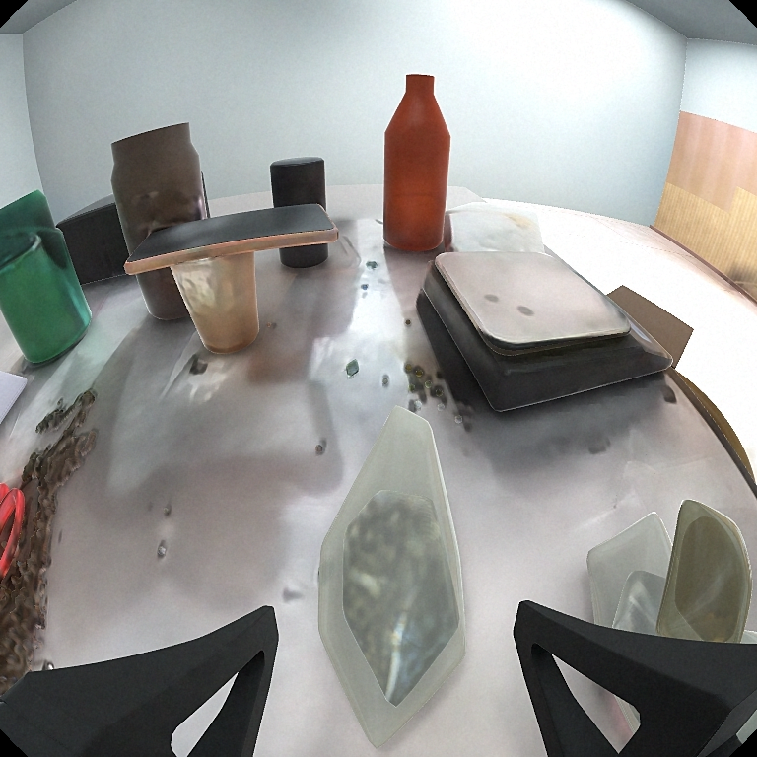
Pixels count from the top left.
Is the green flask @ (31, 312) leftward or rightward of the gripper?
Left
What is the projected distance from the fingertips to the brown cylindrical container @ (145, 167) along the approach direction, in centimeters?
13.7cm
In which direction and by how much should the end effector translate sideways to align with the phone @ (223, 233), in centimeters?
Left: 12.0cm
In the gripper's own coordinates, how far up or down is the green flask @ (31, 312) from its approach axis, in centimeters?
Up: 13.5cm
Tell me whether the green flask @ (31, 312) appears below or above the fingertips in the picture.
Above
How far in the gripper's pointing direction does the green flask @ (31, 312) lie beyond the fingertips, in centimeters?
15.2cm
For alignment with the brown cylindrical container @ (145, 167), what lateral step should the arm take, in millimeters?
Left: 200mm
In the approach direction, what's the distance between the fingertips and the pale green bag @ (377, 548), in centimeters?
4.7cm
